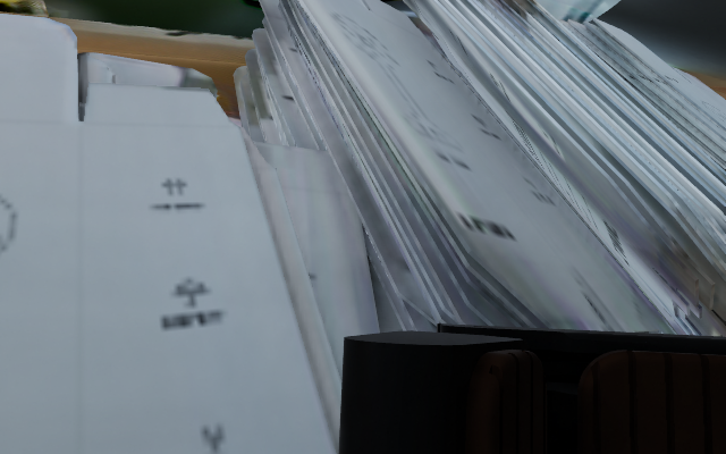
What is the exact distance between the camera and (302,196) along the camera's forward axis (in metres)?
0.202

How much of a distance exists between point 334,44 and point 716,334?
0.645 ft

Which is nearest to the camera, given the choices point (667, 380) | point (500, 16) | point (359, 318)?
point (667, 380)

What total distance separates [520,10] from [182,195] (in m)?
0.250

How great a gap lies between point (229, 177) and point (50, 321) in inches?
2.85

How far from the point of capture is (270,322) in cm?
15.0

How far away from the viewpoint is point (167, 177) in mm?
179

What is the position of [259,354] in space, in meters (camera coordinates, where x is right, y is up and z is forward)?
(-0.026, -0.032, 0.142)

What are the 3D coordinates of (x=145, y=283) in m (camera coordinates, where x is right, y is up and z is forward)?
(-0.057, -0.015, 0.149)

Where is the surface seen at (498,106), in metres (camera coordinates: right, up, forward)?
(0.074, 0.066, 0.309)

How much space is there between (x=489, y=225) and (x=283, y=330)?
0.069m

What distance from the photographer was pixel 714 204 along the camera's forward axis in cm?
22.2

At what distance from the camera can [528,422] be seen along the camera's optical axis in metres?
0.053

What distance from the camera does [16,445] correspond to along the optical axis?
113mm

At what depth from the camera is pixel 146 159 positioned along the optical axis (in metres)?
0.183

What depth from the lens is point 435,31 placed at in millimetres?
339

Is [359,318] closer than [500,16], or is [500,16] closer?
[359,318]

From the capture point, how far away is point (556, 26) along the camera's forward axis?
1.085ft

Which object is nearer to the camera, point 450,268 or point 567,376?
point 567,376

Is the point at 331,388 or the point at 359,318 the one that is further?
the point at 359,318

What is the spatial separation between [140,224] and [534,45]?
0.733 feet

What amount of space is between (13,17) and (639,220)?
0.246 metres

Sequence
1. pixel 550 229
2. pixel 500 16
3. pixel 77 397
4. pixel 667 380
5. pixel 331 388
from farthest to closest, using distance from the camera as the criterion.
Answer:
pixel 500 16, pixel 550 229, pixel 331 388, pixel 77 397, pixel 667 380
